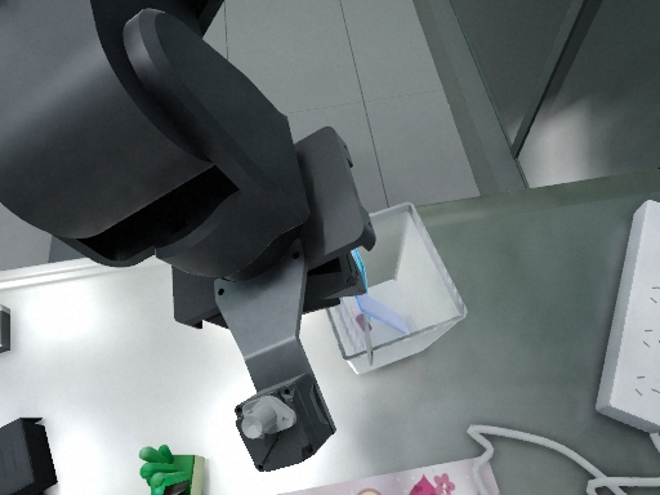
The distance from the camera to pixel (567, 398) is 38.8 cm.
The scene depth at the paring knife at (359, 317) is 31.7 cm.
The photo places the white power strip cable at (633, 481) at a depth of 34.3 cm.
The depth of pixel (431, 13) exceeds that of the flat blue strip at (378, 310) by 145.5 cm.
